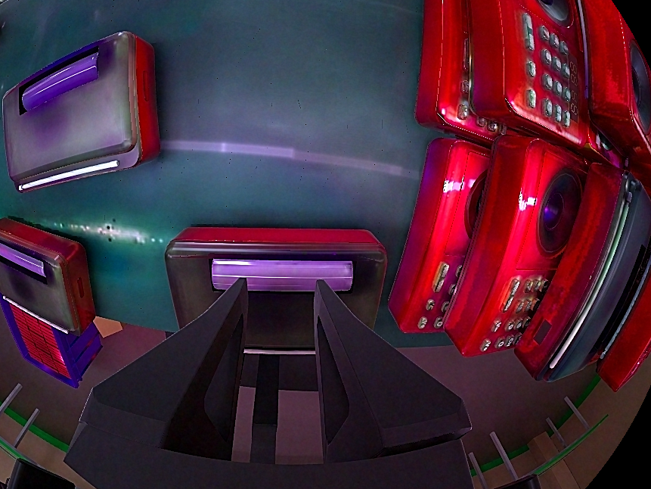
Question: Which is the closer one to the gripper tips, the spot at pixel (330, 24) or the spot at pixel (398, 117)?
Answer: The spot at pixel (398, 117)

